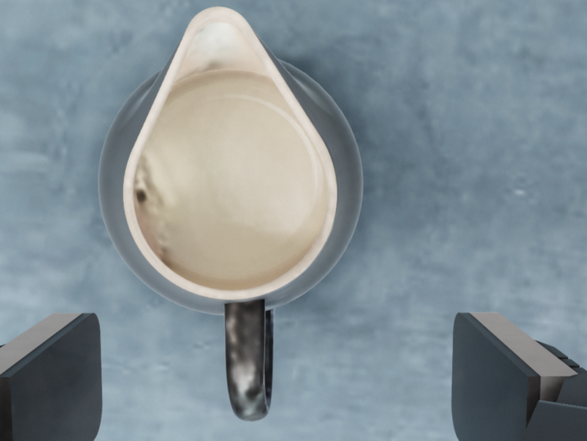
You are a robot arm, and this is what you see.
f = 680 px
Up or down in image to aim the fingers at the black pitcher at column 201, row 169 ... up
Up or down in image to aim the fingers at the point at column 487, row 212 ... up
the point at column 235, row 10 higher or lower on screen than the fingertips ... higher
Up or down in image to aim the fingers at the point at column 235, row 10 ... up
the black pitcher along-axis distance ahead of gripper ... 0.143 metres
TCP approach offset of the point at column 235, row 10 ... 0.147 metres
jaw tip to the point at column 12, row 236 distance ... 0.176 metres
